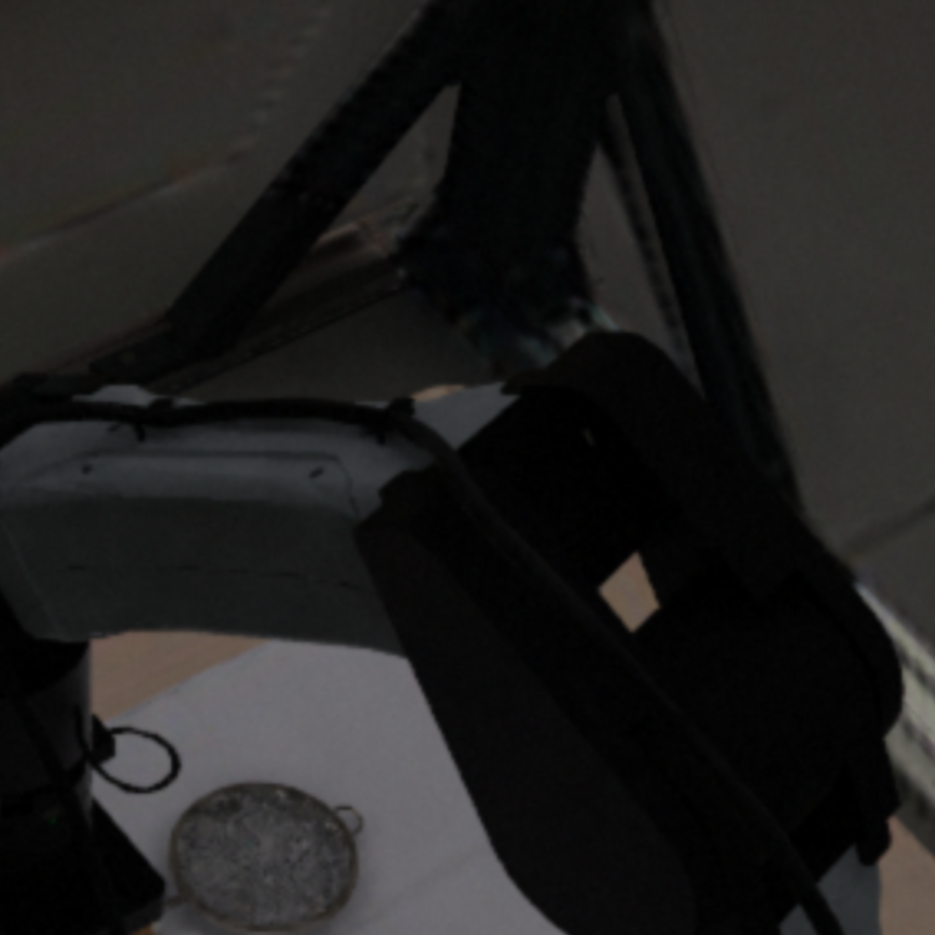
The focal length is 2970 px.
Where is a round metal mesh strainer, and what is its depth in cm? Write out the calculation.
Position in the image: (344, 834)
Edge pixels: (168, 848), (358, 872)
Apparent span = √((358 − 168)² + (872 − 848)²) = 192 px
Physical span ≈ 7.1 cm
Depth = focal length × physical span ÷ apparent span = 2970 × 7.1 ÷ 192 = 109.8 cm
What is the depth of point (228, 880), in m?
1.088
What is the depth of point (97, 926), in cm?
96.6
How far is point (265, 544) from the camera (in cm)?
74.7
